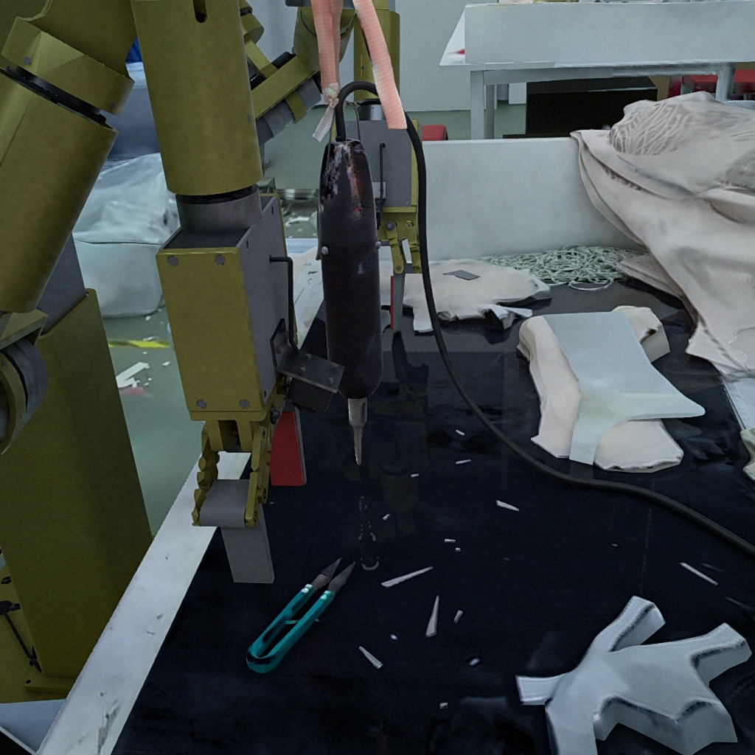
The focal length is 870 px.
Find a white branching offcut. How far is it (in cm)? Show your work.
Location: (658, 684)
Edge pixels: (515, 675), (717, 675)
Size in pixels = 717 − 515 = 202 px
True size ≈ 11.6 cm
Depth = focal length × true size ÷ size in pixels = 870 × 11.6 ÷ 202 = 50.0 cm
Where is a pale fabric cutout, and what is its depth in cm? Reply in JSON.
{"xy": [613, 385], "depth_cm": 76.9}
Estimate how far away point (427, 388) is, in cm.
82.1
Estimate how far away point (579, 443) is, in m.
0.702
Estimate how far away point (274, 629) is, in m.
0.544
